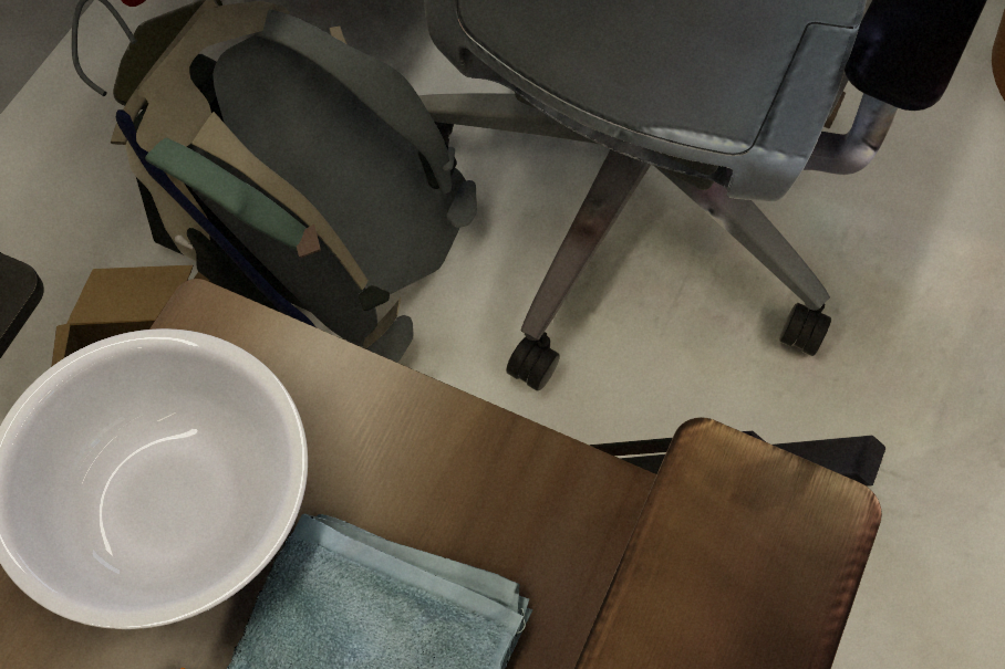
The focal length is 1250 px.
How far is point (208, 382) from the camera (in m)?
0.89
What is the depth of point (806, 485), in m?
0.79
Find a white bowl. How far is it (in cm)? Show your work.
Position in the image: (110, 503)
Endpoints: (153, 329), (153, 626)
Span in the image = 626 - 329 = 297 px
Actual span ≈ 20.8 cm
Distance = focal length × actual span / span in the image = 1250 × 20.8 / 297 = 87.5 cm
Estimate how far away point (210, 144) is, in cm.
135.0
